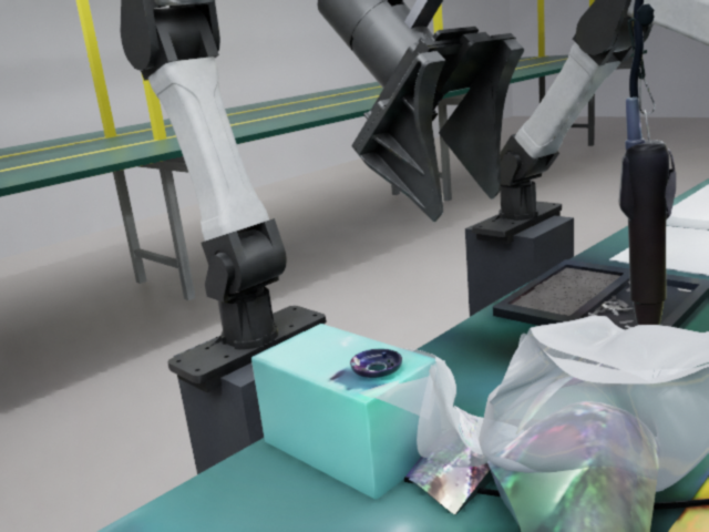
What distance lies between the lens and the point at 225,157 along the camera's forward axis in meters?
0.771

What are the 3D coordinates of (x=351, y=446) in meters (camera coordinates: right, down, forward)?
(-0.002, 0.144, 0.553)

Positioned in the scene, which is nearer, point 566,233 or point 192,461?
point 566,233

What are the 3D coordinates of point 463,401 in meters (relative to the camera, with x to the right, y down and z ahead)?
(0.107, 0.134, 0.681)

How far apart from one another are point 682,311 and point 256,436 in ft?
1.672

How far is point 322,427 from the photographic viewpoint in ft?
1.882

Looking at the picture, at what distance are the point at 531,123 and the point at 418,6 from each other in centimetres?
66.6

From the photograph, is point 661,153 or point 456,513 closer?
point 456,513

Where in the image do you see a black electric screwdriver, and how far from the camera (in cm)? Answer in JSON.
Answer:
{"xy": [648, 241], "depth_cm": 59.2}

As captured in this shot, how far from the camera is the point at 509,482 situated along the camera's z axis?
50.5cm

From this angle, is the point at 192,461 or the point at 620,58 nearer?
the point at 620,58

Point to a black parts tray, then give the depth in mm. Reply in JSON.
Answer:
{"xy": [505, 311], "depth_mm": 854}

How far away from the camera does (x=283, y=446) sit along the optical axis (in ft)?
2.059

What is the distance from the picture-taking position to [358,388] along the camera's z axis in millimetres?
547

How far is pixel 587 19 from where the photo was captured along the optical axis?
982 millimetres

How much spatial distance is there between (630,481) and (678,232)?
72.6cm

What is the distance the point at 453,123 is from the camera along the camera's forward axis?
0.591 m

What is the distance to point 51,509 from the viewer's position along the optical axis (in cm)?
182.5

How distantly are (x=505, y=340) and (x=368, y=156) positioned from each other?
354mm
